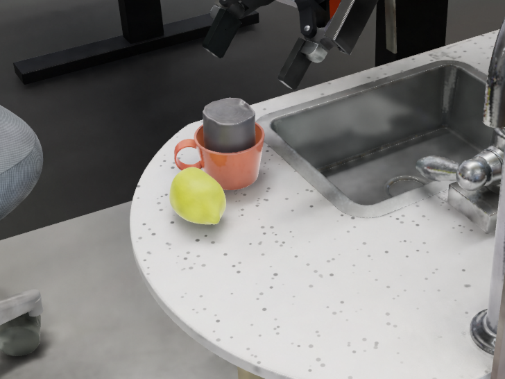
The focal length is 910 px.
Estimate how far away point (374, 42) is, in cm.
224.6
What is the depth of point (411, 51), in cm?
122.2
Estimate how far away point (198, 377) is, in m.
1.329
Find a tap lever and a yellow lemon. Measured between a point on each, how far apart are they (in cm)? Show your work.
Tap lever: at (482, 166), depth ≈ 70.0 cm
Yellow lemon: at (198, 197), depth ≈ 69.5 cm
Gap in the image plane ≈ 21.8 cm
Depth gap = 70.0 - 69.5 = 0.5 cm
Straight-line distance = sqrt(gap in the image plane^2 + depth gap^2) = sqrt(21.8^2 + 0.5^2) = 21.8 cm
